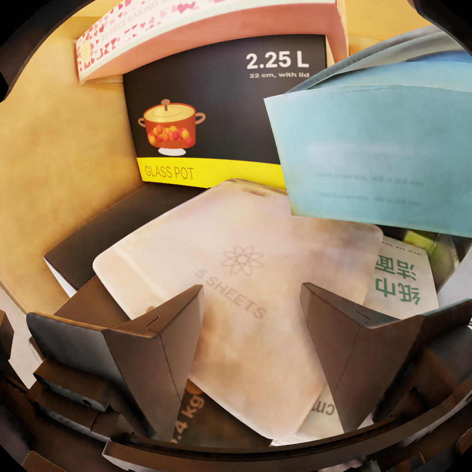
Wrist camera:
Query: How far apart are the fingertips and the spot at [174, 271]? Roughly is fine.
Result: ~5 cm
Query: How far apart are the fingertips and the spot at [249, 77]? Roughly is fine.
Result: ~19 cm
Query: How far apart are the fingertips and the spot at [243, 143]? Roughly is fine.
Result: ~17 cm
